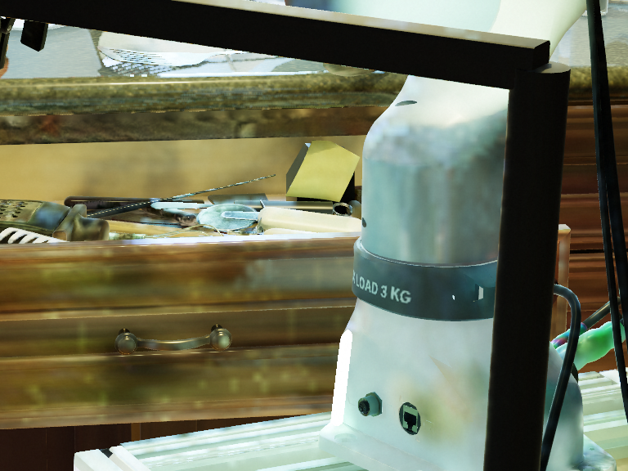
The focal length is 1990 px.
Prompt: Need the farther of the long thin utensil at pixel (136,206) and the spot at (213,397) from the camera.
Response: The long thin utensil at pixel (136,206)

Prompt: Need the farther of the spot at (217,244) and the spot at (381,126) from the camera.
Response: The spot at (217,244)

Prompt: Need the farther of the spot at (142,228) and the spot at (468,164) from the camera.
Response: The spot at (142,228)

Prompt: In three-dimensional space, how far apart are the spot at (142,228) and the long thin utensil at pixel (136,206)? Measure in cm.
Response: 9 centimetres

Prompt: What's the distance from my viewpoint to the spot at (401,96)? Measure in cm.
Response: 144 centimetres

